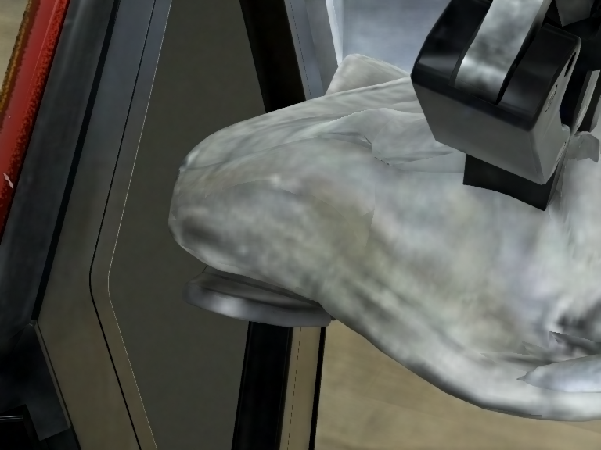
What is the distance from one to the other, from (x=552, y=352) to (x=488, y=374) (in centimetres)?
1.6

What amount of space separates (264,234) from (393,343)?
0.142 ft

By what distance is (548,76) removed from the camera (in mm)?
415

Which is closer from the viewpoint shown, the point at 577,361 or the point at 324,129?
the point at 577,361

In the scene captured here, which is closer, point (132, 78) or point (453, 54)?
point (453, 54)

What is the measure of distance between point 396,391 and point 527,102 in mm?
449

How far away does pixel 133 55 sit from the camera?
581 millimetres

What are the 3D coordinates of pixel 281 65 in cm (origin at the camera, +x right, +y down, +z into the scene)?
(-0.7, -6.3, 83.2)

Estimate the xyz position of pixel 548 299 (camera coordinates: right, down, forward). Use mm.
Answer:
(59, 18, 503)

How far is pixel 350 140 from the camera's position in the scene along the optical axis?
0.536 metres

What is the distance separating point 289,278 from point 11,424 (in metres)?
0.077

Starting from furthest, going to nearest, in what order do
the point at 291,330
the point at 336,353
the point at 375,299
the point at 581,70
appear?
the point at 336,353
the point at 291,330
the point at 375,299
the point at 581,70

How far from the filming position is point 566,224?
508 millimetres

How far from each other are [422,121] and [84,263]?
93 mm

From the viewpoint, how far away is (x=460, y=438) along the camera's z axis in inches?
32.66

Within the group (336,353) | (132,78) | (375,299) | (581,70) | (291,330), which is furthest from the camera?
(336,353)

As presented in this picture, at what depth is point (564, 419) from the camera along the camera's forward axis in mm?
485

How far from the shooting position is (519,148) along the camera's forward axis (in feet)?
1.431

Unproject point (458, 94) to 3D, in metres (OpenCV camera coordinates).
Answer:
(0.031, -0.026, 0.418)

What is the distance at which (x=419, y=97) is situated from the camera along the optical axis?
17.03 inches

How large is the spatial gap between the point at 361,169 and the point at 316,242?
0.080 ft

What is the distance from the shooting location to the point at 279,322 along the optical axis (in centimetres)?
54.1

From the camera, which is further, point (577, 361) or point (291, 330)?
point (291, 330)
